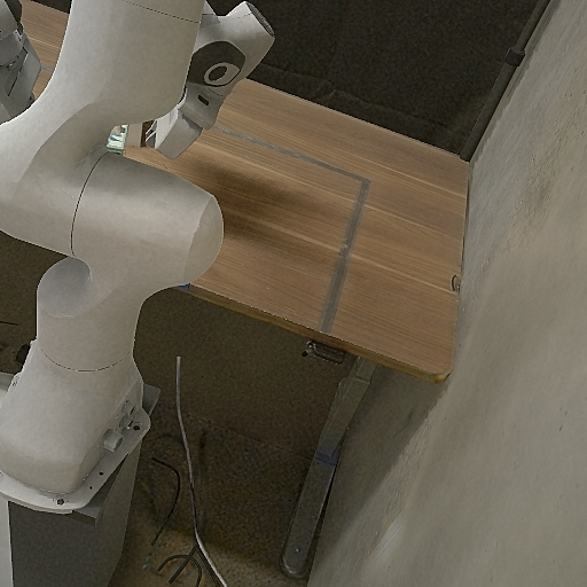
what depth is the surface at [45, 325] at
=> 0.74 m.
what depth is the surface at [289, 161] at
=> 1.47 m.
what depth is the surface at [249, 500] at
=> 1.86 m.
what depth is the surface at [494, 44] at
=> 1.50 m.
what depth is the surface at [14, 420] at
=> 0.78 m.
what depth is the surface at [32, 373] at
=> 0.80 m.
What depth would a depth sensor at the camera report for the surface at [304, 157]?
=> 1.49 m.
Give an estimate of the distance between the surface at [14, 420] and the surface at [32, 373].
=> 0.06 m.
